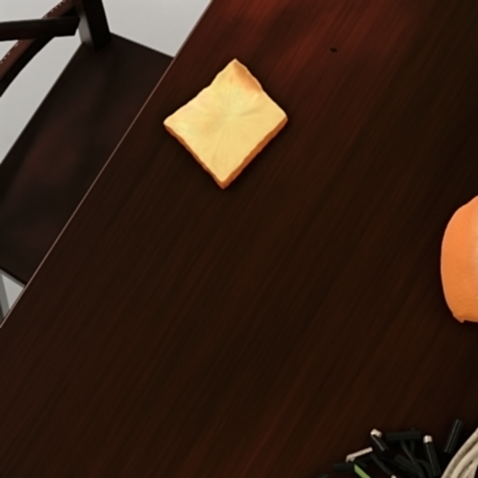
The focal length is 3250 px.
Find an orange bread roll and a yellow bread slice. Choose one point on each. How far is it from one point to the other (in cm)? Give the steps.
Orange bread roll: pixel (475, 277), depth: about 361.9 cm
Yellow bread slice: pixel (250, 125), depth: about 375.2 cm
Gap in the image plane: about 31.1 cm
Depth gap = 375.2 - 361.9 = 13.3 cm
Total distance = sqrt(gap in the image plane^2 + depth gap^2) = sqrt(31.1^2 + 13.3^2) = 33.8 cm
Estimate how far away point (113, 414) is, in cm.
363.9
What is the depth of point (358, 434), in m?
3.615
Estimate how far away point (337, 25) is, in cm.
381.1
